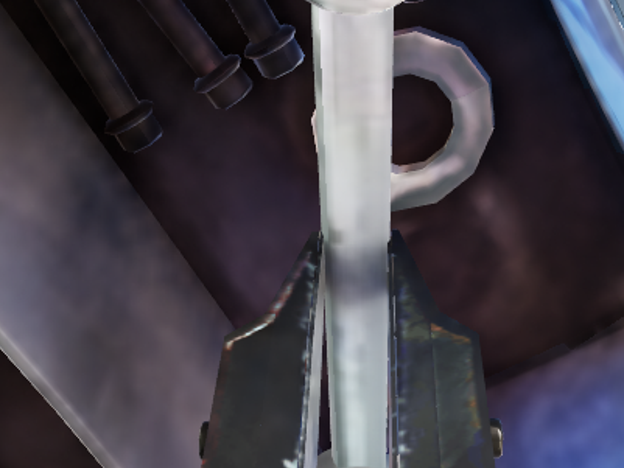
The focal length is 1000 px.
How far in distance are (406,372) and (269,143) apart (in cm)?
9.9

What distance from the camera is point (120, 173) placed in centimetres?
22.2

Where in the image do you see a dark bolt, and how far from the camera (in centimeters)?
[115, 101], 20.7 centimeters

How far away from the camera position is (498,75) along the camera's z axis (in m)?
0.208

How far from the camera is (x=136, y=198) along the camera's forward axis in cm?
22.3

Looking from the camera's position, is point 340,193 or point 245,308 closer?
point 340,193

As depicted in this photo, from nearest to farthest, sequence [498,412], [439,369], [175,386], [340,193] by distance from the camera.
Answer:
1. [439,369]
2. [340,193]
3. [175,386]
4. [498,412]

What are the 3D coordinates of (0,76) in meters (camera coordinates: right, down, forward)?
(-0.059, -0.030, 0.194)

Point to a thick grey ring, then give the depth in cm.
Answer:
[436,66], 20.2 cm

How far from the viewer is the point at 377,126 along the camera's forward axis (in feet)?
0.472

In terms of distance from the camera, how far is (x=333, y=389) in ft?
0.610

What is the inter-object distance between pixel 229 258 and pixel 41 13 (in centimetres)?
6.7

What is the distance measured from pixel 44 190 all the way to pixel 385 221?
7.0cm

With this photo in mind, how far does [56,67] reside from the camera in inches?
8.38

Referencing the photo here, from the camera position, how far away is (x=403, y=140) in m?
0.216

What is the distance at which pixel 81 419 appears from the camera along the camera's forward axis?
167mm

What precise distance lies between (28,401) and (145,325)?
0.067 meters

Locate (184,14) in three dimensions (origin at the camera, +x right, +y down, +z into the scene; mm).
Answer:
(-25, -44, 200)

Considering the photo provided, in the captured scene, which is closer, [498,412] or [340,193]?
[340,193]
